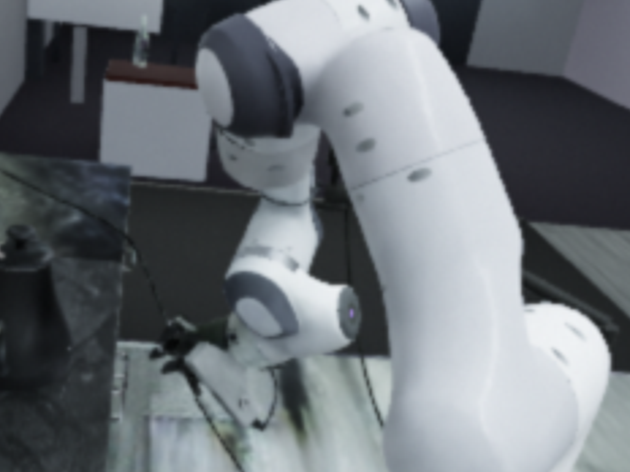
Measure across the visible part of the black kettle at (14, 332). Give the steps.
Actual span ≈ 15.5 cm
Edges: (14, 269), (14, 389)
Span in the image = 389 - 269 = 120 px
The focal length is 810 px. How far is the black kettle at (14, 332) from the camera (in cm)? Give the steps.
Depth = focal length * actual span / span in the image = 810 * 15.5 / 120 = 104.6 cm
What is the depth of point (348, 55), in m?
0.593
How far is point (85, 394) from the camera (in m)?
1.039
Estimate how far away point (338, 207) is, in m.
1.112
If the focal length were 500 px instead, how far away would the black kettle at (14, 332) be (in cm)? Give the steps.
Depth = focal length * actual span / span in the image = 500 * 15.5 / 120 = 64.6 cm
